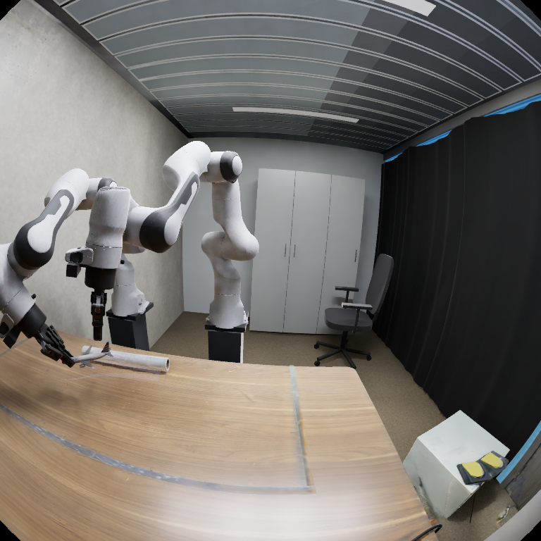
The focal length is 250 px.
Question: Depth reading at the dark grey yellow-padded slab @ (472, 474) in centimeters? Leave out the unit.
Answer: 63.7

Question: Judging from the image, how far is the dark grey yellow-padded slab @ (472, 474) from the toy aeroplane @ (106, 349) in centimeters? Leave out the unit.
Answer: 156.8

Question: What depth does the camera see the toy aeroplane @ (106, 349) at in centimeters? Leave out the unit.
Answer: 53.2

